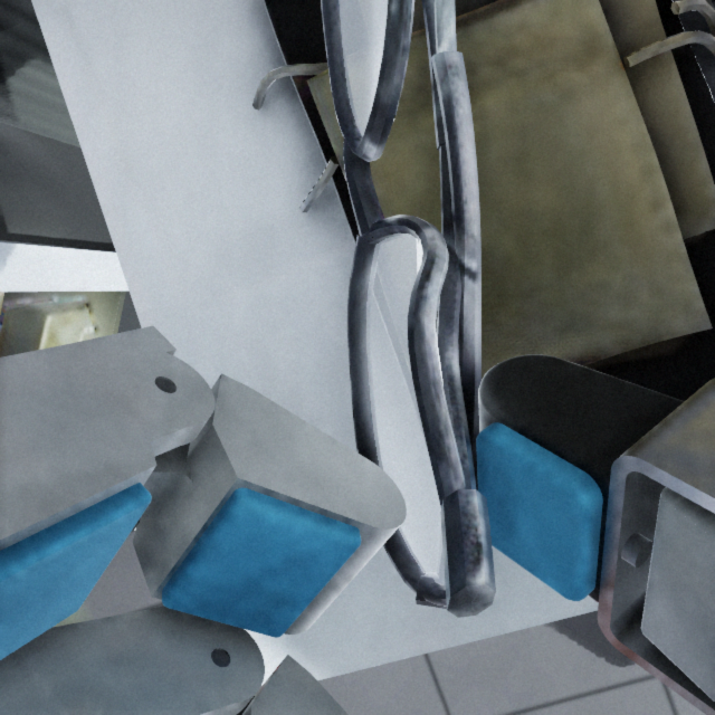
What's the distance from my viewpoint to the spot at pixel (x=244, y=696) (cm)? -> 11.2 cm
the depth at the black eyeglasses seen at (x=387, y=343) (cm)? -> 13.1 cm
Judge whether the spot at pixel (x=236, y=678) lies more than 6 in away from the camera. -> no
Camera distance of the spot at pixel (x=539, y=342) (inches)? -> 7.4 in
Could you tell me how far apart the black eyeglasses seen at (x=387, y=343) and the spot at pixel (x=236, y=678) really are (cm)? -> 5.4 cm
